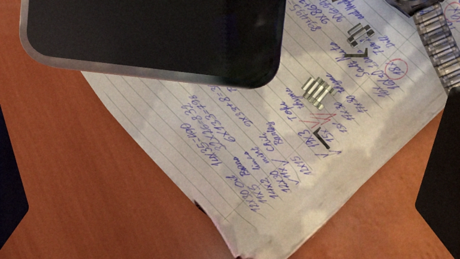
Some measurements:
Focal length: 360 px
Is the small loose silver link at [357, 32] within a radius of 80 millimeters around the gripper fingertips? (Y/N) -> N.
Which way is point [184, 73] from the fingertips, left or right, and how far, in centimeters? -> Left by 1.1 centimeters.
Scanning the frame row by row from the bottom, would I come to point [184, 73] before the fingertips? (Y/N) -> N.
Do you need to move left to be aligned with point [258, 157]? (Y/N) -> N.
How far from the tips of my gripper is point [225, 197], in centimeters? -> 13.4 centimeters.
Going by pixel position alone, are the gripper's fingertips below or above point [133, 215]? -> Above.
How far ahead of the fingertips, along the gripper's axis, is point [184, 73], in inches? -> 1.8 inches.
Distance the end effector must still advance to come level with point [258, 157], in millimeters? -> 113 millimeters.
